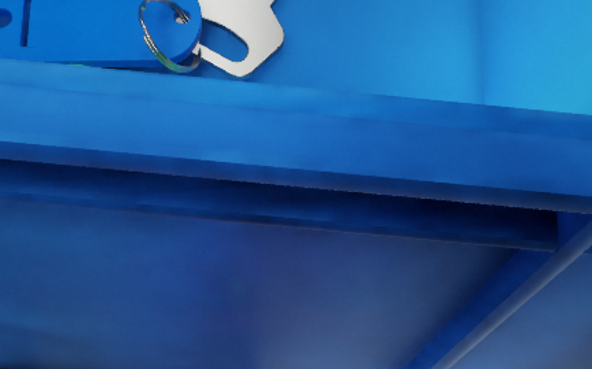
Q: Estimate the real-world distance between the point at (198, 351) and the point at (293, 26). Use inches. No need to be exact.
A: 3 inches
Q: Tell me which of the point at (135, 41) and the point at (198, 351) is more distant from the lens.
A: the point at (135, 41)
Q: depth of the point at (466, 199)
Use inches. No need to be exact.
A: 3 inches
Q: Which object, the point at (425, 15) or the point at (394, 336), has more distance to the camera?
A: the point at (425, 15)
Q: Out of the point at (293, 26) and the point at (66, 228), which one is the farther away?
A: the point at (293, 26)
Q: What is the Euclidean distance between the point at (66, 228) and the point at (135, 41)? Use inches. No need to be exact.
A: 4 inches
